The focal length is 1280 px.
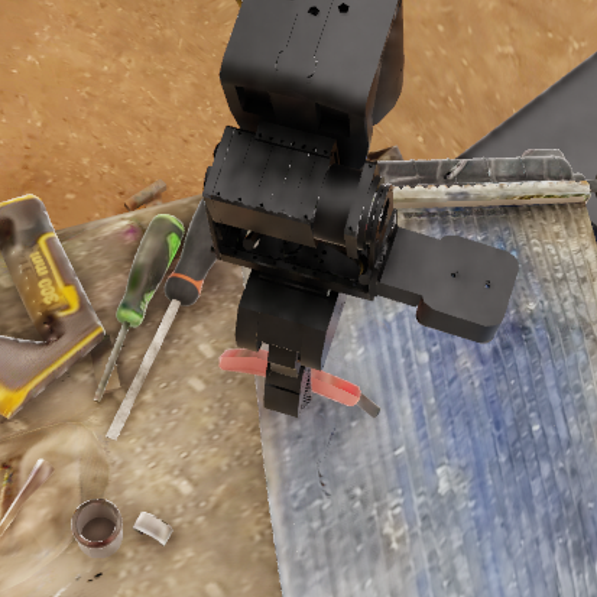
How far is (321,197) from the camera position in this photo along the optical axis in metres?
0.67

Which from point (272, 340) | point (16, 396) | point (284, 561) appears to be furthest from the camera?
point (16, 396)

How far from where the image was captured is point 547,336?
100.5cm

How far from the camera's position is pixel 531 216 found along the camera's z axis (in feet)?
3.48

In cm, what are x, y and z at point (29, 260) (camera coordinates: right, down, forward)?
(-21.1, -2.9, 100.3)

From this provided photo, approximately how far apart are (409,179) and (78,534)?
0.39 meters

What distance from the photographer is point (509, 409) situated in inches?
38.18

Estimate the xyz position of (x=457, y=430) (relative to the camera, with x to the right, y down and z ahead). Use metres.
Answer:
(0.119, 0.098, 0.959)

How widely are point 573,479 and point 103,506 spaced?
346mm

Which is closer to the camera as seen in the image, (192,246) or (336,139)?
(336,139)

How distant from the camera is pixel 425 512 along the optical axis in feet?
3.03

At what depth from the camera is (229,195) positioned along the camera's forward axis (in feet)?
2.19

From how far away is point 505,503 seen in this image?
0.94 metres

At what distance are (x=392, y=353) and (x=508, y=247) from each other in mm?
142

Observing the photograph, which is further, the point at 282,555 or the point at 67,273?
the point at 67,273

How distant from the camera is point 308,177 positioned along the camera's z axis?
66.7 cm

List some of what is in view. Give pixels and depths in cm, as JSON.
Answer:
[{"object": "socket", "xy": [104, 526], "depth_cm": 93.7}]

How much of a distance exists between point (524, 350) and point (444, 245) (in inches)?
11.59
